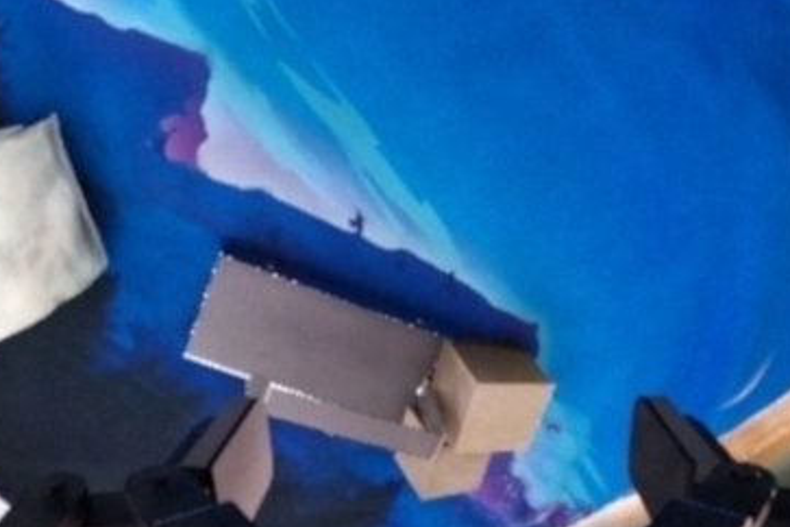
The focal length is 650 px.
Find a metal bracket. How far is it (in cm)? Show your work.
Location: (364, 388)
Edges: (200, 311), (434, 399)
Size in pixels = √((434 - 200)² + (399 - 311)²) = 250 px
Physical size ≈ 17.7 cm
Depth = focal length × physical size / size in pixels = 650 × 17.7 / 250 = 46.0 cm
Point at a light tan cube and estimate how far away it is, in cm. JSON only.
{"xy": [501, 388], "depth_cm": 41.8}
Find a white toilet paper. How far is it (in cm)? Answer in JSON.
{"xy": [18, 197], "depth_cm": 30.4}
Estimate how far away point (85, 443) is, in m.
0.450
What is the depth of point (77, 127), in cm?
34.9
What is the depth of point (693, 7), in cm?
38.9
